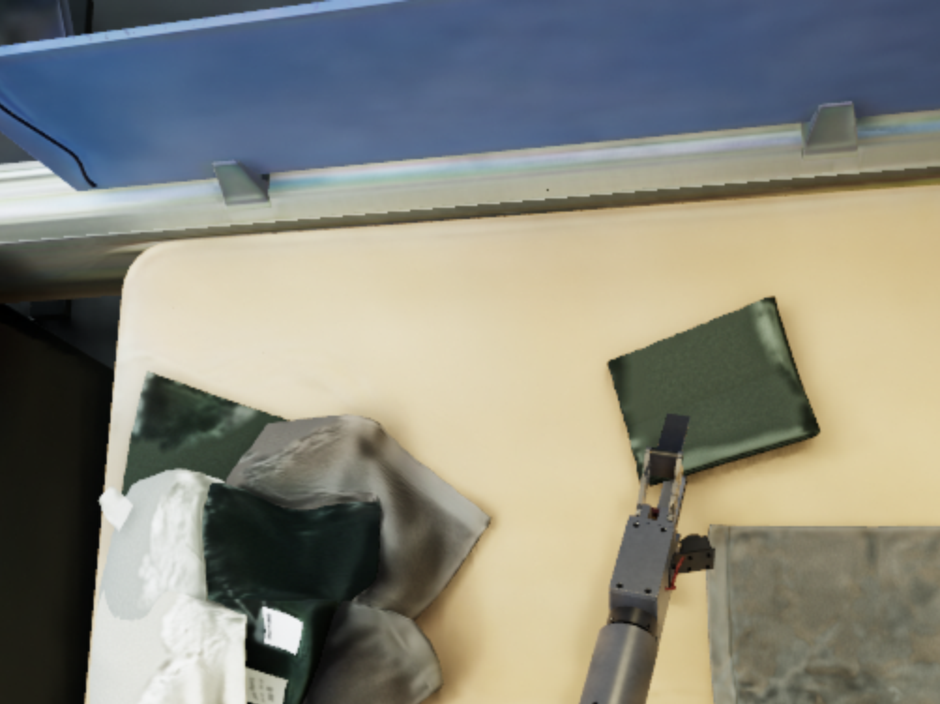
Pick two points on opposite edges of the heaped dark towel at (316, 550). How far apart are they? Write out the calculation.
Actual size ≈ 17.2 cm
Edges: (202, 541), (379, 555)
Apparent size = √((379 - 202)² + (555 - 541)²) = 178 px
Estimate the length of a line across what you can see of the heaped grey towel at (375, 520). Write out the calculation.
Actual size ≈ 24.9 cm
Edges: (265, 426), (449, 583)
Apparent size = √((449 - 265)² + (583 - 426)²) = 242 px
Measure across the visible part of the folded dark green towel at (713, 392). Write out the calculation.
Actual size ≈ 16.9 cm
Edges: (623, 423), (795, 365)
Apparent size = √((795 - 623)² + (423 - 365)²) = 182 px
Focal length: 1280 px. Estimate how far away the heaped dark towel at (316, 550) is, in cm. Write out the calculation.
Depth = focal length × actual size / apparent size = 1280 × 17.2 / 178 = 123.7 cm
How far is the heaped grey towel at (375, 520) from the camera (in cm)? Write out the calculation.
Depth = focal length × actual size / apparent size = 1280 × 24.9 / 242 = 131.7 cm
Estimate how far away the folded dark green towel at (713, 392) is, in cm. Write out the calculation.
Depth = focal length × actual size / apparent size = 1280 × 16.9 / 182 = 118.9 cm
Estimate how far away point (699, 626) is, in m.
1.207
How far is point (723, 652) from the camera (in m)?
1.193
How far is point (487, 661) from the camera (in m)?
1.251
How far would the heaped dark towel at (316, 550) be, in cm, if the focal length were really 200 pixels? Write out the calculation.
Depth = focal length × actual size / apparent size = 200 × 17.2 / 178 = 19.3 cm
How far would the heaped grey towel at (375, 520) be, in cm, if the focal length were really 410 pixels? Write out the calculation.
Depth = focal length × actual size / apparent size = 410 × 24.9 / 242 = 42.2 cm
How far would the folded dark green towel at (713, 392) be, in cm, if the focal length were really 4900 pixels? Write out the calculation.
Depth = focal length × actual size / apparent size = 4900 × 16.9 / 182 = 455.0 cm
